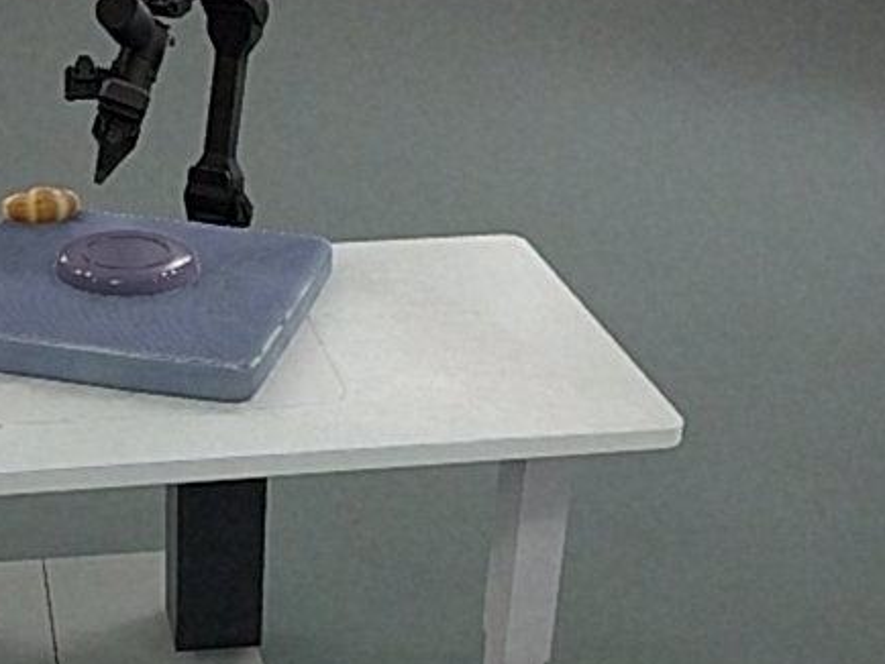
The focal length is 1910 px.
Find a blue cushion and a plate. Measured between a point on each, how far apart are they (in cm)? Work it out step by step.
Blue cushion: at (11, 290), depth: about 228.2 cm
Plate: at (125, 255), depth: about 232.6 cm
Gap in the image plane: about 14.3 cm
Depth gap = 232.6 - 228.2 = 4.4 cm
Distance = sqrt(gap in the image plane^2 + depth gap^2) = sqrt(14.3^2 + 4.4^2) = 15.0 cm
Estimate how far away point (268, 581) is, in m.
3.356
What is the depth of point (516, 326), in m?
2.351
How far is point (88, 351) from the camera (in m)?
2.160
